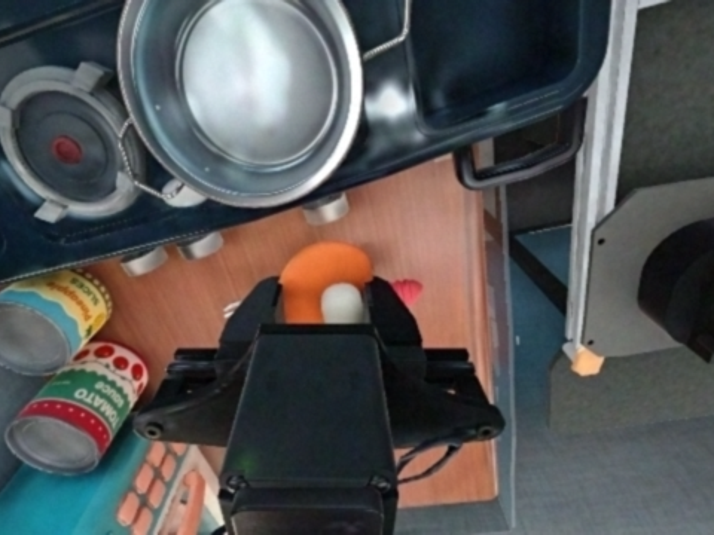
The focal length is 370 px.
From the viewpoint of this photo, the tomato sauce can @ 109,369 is 28.5 centimetres away.
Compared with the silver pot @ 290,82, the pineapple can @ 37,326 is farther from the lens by 6.1 centimetres.
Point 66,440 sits 25.3 centimetres from the camera.
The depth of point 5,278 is 22.7 centimetres.
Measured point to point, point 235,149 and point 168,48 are 5.1 centimetres apart.
